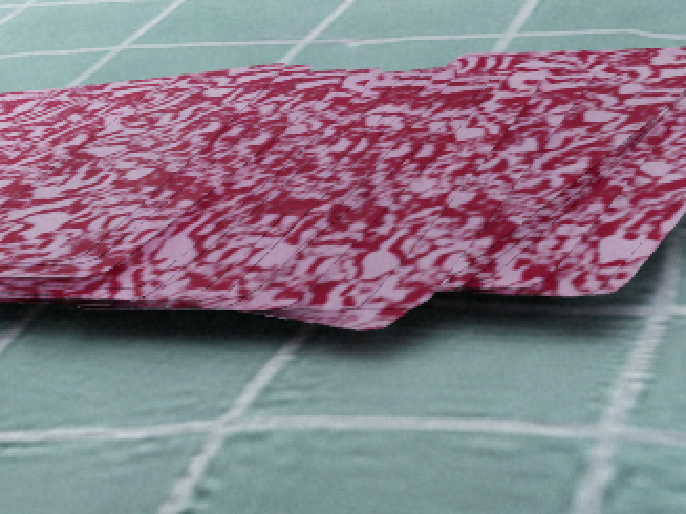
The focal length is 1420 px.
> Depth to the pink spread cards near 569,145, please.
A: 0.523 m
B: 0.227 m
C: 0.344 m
B
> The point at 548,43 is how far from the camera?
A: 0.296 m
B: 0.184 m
A
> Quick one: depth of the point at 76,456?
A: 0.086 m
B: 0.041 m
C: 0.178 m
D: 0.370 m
C
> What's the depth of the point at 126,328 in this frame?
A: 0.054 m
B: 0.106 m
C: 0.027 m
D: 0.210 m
D
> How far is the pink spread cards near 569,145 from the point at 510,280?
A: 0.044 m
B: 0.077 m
A
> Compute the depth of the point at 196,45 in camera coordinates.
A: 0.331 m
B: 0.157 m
A
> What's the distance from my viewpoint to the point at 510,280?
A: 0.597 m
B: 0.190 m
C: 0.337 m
B
